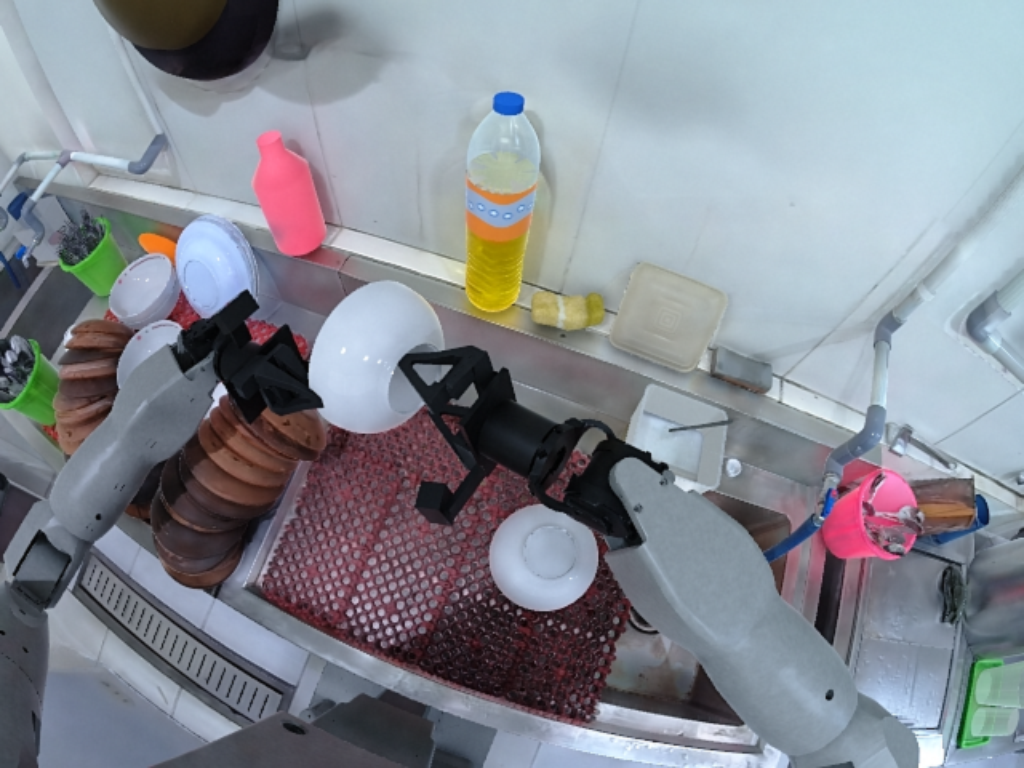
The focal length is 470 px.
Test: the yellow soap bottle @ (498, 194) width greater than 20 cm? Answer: no
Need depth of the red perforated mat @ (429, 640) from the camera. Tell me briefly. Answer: The distance between the lens and the red perforated mat @ (429, 640) is 63 cm.
